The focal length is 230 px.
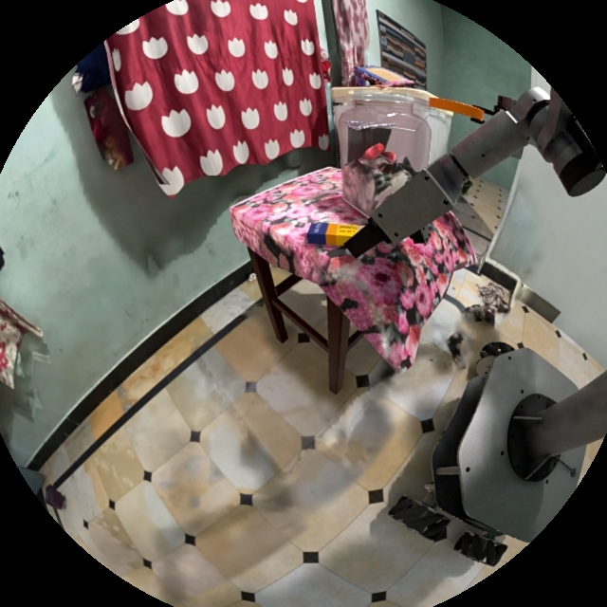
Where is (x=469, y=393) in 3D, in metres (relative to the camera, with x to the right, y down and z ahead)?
(0.532, 0.288, 0.555)

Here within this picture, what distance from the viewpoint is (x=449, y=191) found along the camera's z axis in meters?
0.163

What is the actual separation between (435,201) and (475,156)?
72mm

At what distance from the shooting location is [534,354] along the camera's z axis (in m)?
0.432

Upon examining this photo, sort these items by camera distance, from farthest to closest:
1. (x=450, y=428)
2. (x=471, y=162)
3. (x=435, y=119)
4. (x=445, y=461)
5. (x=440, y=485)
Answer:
(x=435, y=119)
(x=450, y=428)
(x=445, y=461)
(x=440, y=485)
(x=471, y=162)

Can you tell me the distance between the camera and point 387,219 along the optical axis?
8.44 inches

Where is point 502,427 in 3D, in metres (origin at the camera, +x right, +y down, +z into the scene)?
(0.484, 0.302, 0.343)

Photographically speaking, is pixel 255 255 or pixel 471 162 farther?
pixel 255 255

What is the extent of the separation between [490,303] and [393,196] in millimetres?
1131

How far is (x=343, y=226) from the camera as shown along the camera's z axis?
35.0 centimetres

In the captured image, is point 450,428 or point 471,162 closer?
point 471,162

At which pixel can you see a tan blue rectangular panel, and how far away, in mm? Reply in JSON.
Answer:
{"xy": [391, 80], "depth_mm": 680}

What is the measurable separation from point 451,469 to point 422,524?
0.171m

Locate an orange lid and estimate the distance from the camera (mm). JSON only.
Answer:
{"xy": [451, 108], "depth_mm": 226}

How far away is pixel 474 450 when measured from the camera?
1.085ft

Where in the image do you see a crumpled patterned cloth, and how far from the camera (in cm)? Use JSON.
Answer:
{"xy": [494, 301], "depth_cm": 88.6}

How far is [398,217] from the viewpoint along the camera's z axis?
0.204 metres

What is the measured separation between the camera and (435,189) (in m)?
0.157

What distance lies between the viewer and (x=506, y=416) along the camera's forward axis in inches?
13.96

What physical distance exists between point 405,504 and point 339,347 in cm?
49.8
